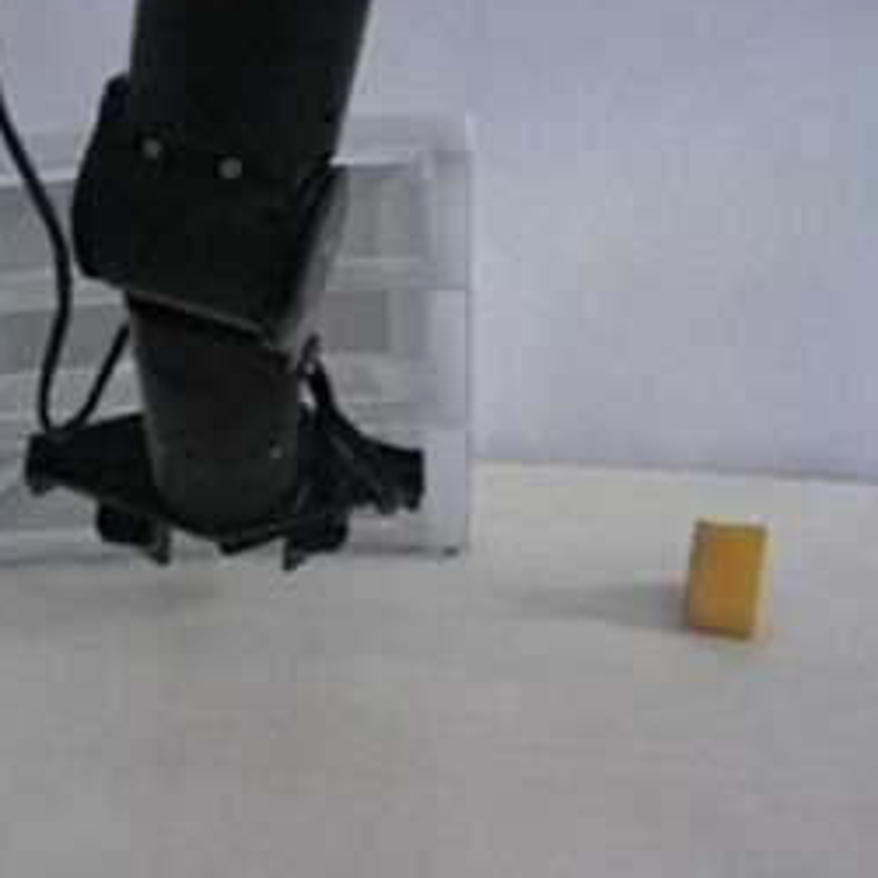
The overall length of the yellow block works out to 2 inches.
